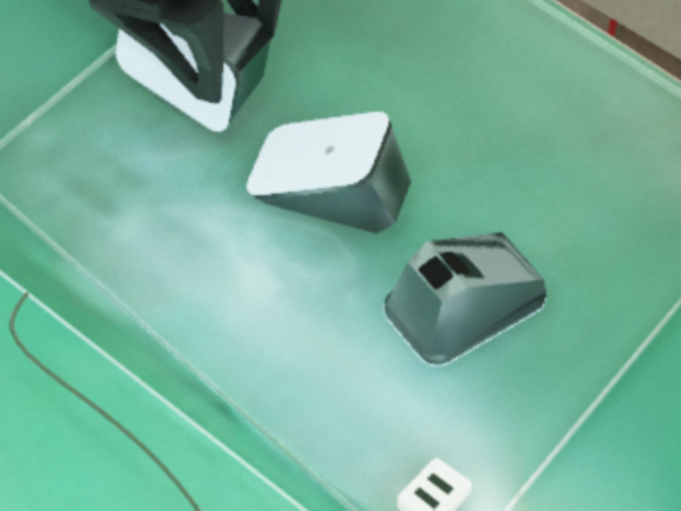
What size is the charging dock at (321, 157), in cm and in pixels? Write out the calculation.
Actual size ≈ 7.3 cm
Endpoints: (264, 141), (411, 182)
Size in pixels = √((411 − 264)² + (182 − 141)²) = 153 px
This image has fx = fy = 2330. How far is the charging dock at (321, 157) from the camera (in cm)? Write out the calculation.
Distance = focal length × actual size ÷ size in pixels = 2330 × 7.3 ÷ 153 = 111.2 cm
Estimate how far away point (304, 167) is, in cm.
108.7
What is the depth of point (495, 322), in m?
1.061
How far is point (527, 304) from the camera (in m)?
1.068
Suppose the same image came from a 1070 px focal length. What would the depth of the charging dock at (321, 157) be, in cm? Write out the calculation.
Distance = focal length × actual size ÷ size in pixels = 1070 × 7.3 ÷ 153 = 51.1 cm
